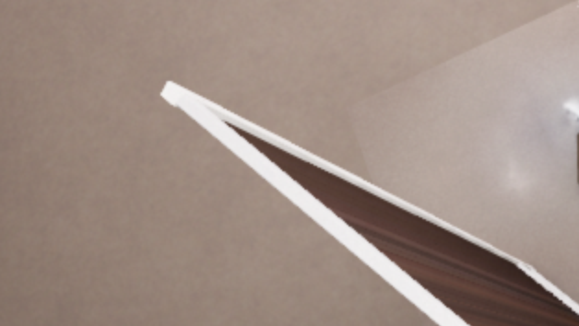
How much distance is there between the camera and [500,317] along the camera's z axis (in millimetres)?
1307

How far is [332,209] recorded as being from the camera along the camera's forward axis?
3.852ft

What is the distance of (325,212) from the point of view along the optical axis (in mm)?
1067

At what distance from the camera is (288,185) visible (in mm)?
1090

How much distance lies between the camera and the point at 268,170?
1.103 metres

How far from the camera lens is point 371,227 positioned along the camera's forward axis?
126.5cm
